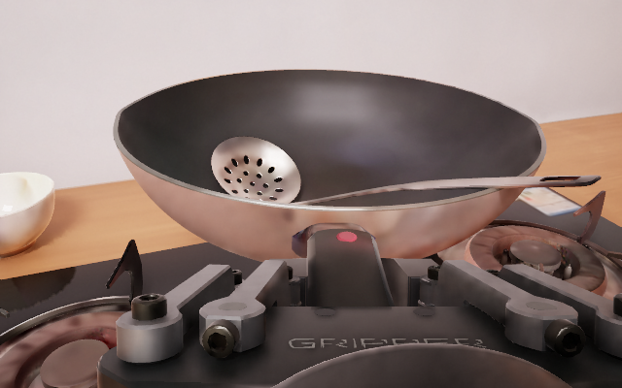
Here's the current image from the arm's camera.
Q: What's the straight-line gap from fingertip to the steel slotted spoon at 269,157? (in mm) Digits only.
A: 239
Q: gripper has to go right for the pan support at 130,261? (yes/no)
A: no
Q: How much more forward travel do the fingers need to be level with the pan support at 130,261? (in mm) Digits only.
A: 216
